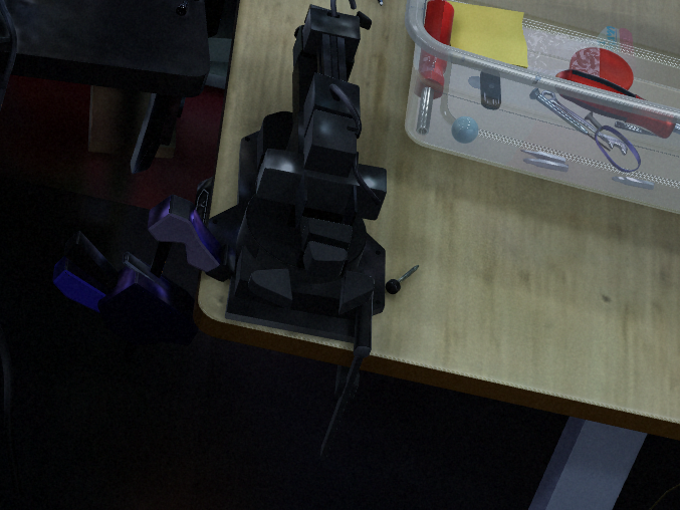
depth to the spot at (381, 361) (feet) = 9.3
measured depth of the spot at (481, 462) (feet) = 12.7
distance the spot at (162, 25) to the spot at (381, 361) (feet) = 1.4
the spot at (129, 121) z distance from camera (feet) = 13.4
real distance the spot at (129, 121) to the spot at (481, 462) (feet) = 2.0
